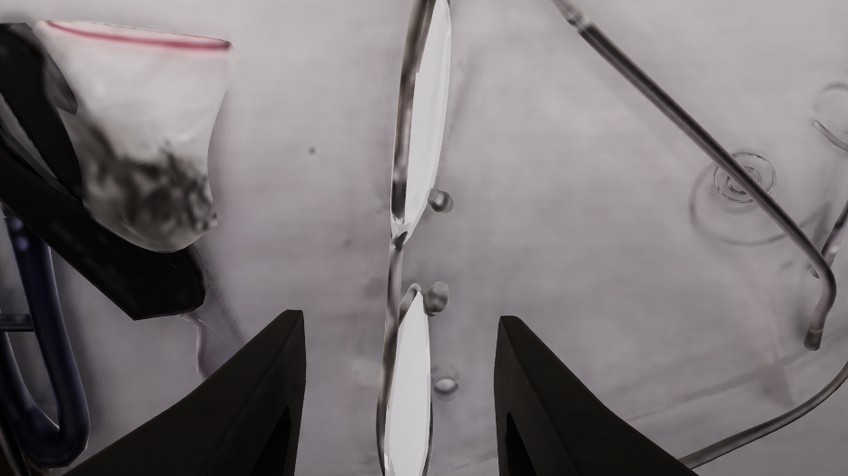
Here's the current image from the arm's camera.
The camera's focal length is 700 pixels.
What left/right and up/down correction puts the metal eyeglasses at x=395, y=431 dead ahead of the jaws? Reply in plain English.
Approximately 0.2 cm left and 3.5 cm down.
What lateral offset do the fingertips have to make up to be aligned with the black knife at x=24, y=79? Reply in plain English.
Roughly 8.4 cm left.
fingertips to pixel x=697, y=68 under 20 cm?
yes
Does pixel x=53, y=281 lie on the left-hand or right-hand side of the gripper? Reply in plain English.
Left, judging by the image.
Is the gripper going to be short of the black knife at x=24, y=79 even after moving 10 cm in the direction it points?
no
